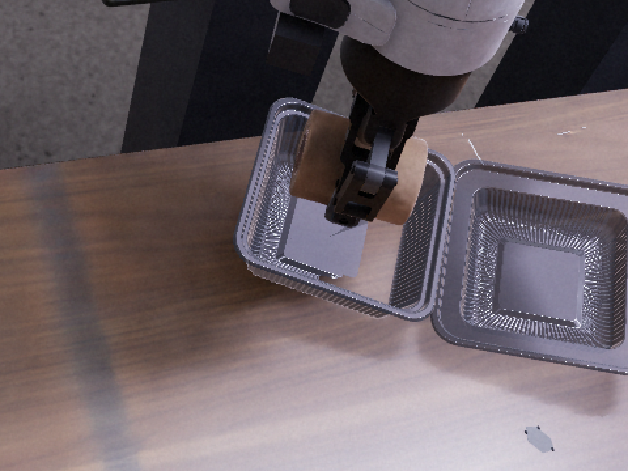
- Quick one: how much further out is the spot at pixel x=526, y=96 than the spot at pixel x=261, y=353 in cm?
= 79.2
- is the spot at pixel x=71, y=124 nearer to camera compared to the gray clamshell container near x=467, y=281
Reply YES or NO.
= NO
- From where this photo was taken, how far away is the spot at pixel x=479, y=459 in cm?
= 83.6
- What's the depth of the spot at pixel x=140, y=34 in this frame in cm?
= 205.5
